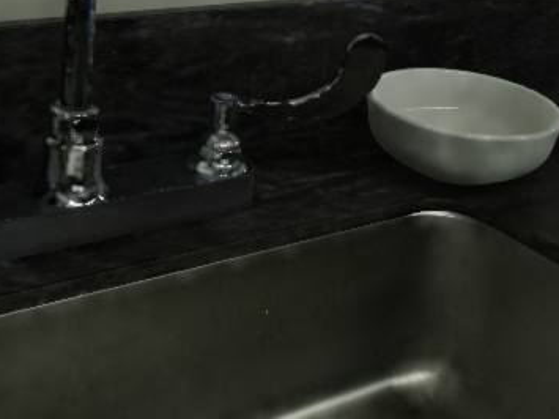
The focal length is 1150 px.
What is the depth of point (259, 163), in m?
0.783
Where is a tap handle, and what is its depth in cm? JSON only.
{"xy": [362, 70], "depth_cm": 71.8}
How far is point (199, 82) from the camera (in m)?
0.763
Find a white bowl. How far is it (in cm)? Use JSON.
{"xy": [429, 137], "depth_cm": 74.3}
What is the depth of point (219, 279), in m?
0.669
